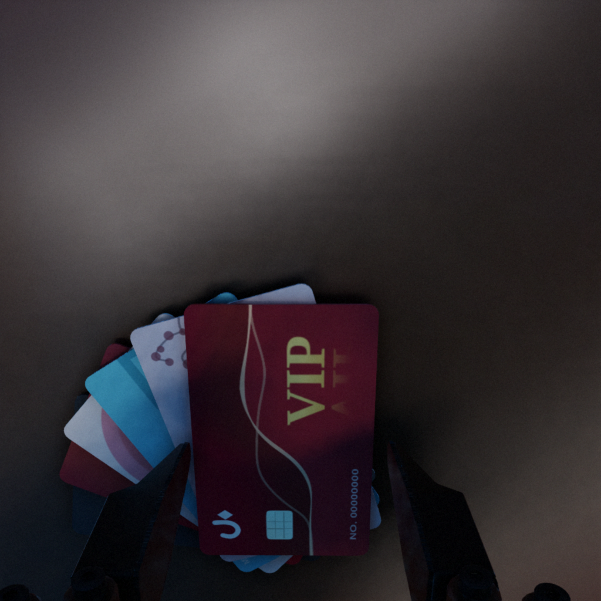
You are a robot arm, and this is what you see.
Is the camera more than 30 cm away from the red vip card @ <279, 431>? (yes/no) no
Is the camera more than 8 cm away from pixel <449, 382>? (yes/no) yes
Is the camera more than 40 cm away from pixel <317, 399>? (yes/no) no
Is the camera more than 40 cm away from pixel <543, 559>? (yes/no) no
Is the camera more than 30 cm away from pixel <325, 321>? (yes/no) no
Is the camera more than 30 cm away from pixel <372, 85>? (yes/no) no
